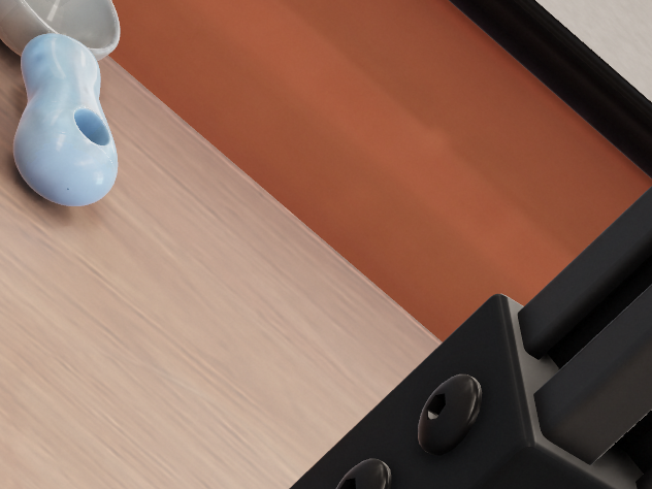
From the lens, the spot at (x=180, y=434) is about 0.924 metres away.
Of the two, the spot at (x=132, y=130) and the spot at (x=27, y=481), the one nearest the camera is the spot at (x=27, y=481).
From the lens, the scoop at (x=55, y=57) is about 0.970 metres away.
A straight line from the scoop at (x=55, y=57) to the spot at (x=27, y=481) would be 0.136 metres long.
From the lens, the spot at (x=216, y=225) is about 1.011 metres away.
Straight-line distance, the spot at (x=132, y=130) to the spot at (x=216, y=225): 0.029 metres.
